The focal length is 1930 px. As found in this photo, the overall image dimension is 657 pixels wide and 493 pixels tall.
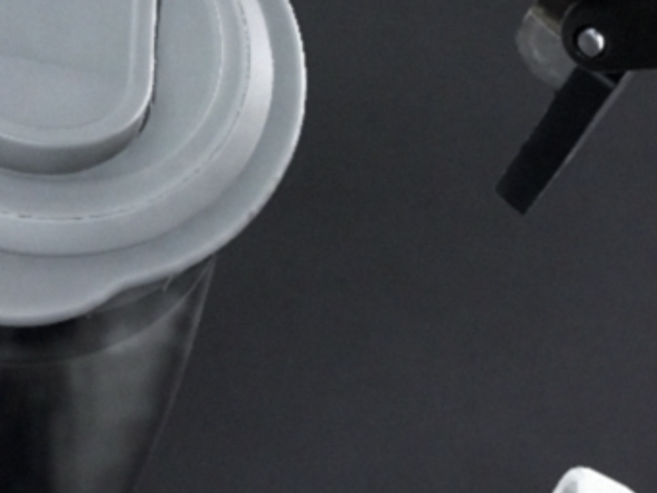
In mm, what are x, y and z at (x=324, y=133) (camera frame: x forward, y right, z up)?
(592, -1, 35)

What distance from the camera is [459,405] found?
56.3cm

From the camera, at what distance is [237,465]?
0.538 metres

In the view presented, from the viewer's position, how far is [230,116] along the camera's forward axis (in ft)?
1.009

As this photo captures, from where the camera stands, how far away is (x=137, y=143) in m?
0.301

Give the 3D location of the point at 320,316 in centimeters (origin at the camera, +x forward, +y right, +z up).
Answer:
(56.4, -0.2, -2.0)

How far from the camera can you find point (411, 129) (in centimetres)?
60.0

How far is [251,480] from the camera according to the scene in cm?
53.7

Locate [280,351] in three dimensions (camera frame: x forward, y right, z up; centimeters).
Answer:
(55.6, -1.4, -3.0)

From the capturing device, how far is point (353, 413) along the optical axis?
554mm

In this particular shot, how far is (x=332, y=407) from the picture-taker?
55.3 centimetres

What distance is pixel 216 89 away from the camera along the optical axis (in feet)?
1.013
